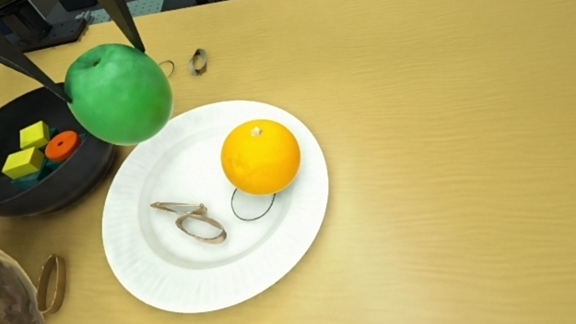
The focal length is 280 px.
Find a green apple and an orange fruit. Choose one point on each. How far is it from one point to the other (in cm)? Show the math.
Green apple: pixel (122, 114), depth: about 20.7 cm
Orange fruit: pixel (259, 150), depth: about 23.2 cm
Offset in the image plane: about 10.6 cm
Depth offset = 23.2 - 20.7 = 2.5 cm
Straight-line distance = sqrt(offset in the image plane^2 + depth offset^2) = sqrt(10.6^2 + 2.5^2) = 10.9 cm
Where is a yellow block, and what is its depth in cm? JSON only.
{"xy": [24, 159], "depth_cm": 30.9}
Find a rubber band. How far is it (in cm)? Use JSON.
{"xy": [59, 288], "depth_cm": 25.6}
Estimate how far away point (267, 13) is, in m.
0.492
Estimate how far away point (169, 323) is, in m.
0.228
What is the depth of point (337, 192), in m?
0.267
